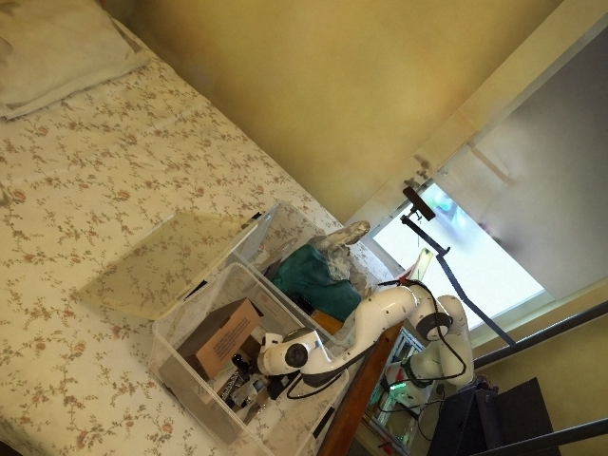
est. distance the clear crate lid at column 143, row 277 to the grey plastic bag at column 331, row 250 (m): 0.7
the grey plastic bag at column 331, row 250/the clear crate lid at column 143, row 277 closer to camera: clear crate lid
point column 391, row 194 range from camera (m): 2.3
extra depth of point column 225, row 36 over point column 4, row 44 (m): 0.9
